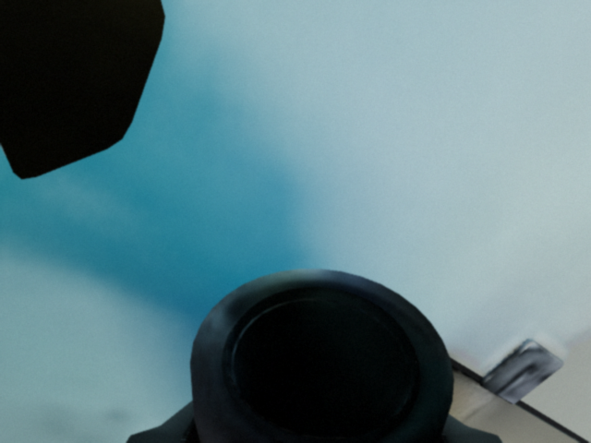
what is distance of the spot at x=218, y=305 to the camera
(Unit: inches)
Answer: 4.7
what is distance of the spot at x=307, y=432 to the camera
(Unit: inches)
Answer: 4.7
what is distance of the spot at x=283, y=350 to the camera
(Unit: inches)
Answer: 5.2
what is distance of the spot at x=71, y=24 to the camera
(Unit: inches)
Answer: 4.4
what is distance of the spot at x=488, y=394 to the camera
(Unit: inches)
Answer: 8.9
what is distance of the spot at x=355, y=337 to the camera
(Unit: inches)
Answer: 5.1
